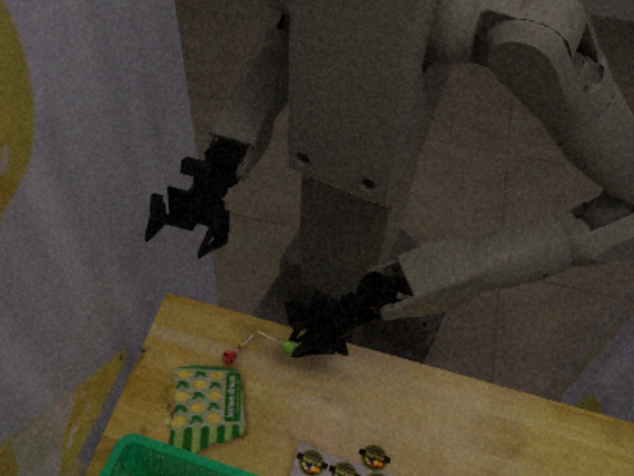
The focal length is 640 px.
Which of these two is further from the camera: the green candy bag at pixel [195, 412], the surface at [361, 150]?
The green candy bag at pixel [195, 412]
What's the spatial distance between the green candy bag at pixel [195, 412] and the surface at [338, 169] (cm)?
Around 53.1 centimetres
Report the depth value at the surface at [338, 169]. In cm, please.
Around 105.9 centimetres
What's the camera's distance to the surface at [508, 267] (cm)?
Around 106.6 centimetres
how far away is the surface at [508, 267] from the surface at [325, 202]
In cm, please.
Around 36.5 centimetres
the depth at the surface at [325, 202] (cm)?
Around 124.4 centimetres
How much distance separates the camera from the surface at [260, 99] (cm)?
Around 120.6 centimetres
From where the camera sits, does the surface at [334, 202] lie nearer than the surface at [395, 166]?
No
